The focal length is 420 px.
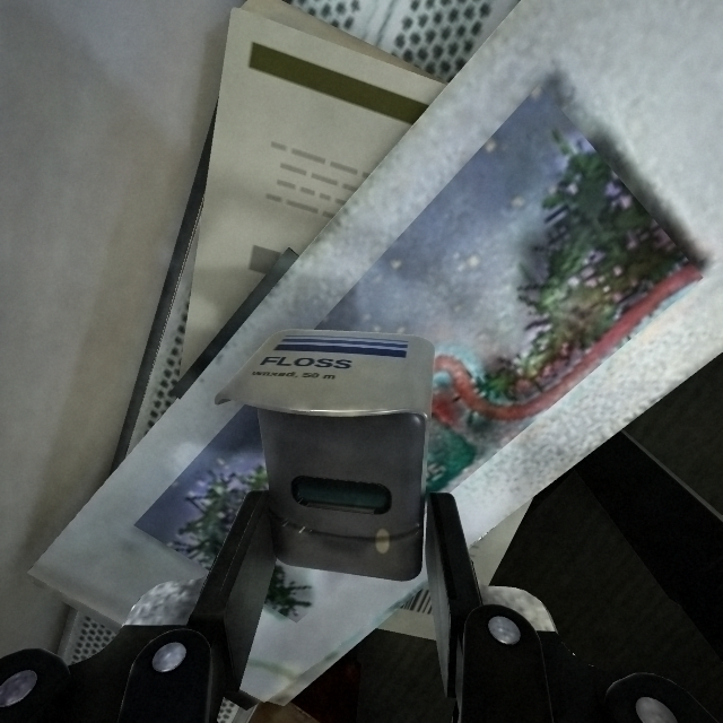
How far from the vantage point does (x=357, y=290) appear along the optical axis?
0.427 feet

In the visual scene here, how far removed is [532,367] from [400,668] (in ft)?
3.426

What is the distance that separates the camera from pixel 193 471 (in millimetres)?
154

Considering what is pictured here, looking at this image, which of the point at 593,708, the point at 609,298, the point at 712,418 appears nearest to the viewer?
the point at 593,708

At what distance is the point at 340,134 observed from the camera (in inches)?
4.64

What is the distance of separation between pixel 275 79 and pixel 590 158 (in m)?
0.089

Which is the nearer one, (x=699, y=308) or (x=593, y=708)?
(x=593, y=708)

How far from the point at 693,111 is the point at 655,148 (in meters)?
0.012

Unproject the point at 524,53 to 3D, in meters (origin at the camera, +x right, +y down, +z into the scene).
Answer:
(0.042, -0.079, 0.108)

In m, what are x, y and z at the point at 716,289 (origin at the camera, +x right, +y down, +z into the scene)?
(0.110, -0.022, 0.130)

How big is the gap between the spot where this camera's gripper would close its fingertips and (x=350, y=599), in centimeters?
8.8

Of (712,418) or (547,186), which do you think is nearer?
(547,186)

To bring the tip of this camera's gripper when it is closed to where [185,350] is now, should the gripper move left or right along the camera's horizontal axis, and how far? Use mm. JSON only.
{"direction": "left", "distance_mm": 56}

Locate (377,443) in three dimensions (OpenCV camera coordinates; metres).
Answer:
(0.004, 0.017, 0.090)

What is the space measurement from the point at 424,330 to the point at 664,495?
1.456ft

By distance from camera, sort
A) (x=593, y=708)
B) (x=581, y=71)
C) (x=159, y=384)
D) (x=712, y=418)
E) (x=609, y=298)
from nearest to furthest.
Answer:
(x=593, y=708)
(x=581, y=71)
(x=609, y=298)
(x=159, y=384)
(x=712, y=418)

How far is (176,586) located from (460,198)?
0.118 meters

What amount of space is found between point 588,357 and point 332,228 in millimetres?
92

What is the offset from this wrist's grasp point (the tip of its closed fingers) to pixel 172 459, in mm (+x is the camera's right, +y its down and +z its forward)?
(-66, -7, 40)

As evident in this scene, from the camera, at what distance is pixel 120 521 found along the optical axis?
163 millimetres

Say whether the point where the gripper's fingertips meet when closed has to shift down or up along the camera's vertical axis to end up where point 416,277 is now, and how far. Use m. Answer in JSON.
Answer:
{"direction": "up", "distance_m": 0.068}

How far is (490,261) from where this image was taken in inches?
4.99

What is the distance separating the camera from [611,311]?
132 millimetres

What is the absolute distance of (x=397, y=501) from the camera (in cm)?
9.5

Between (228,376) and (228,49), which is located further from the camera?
(228,376)

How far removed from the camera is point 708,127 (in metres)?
0.114

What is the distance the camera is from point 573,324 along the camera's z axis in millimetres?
134
